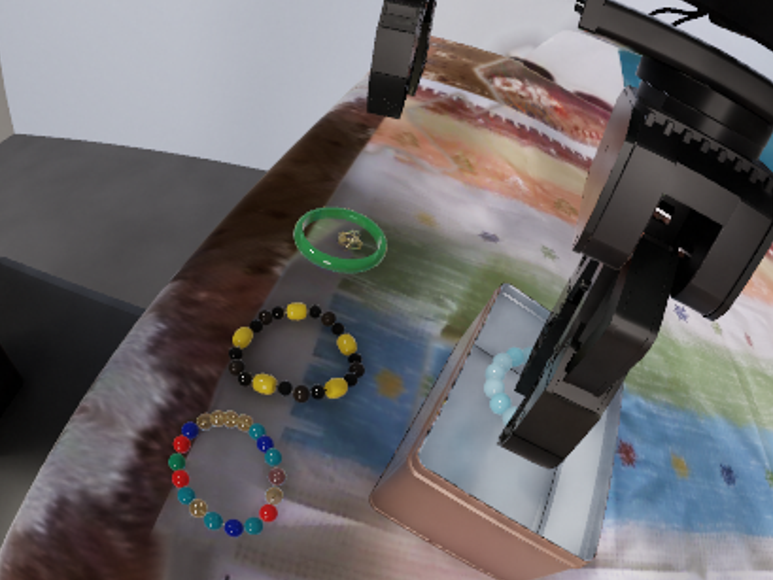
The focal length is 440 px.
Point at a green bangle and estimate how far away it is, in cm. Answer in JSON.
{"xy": [312, 257], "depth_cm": 32.9}
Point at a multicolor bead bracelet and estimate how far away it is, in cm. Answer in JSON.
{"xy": [240, 422], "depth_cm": 22.5}
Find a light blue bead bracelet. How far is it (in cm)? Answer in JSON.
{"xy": [490, 388], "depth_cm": 24.3}
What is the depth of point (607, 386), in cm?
13.8
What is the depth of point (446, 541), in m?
0.212
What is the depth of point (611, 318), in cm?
11.7
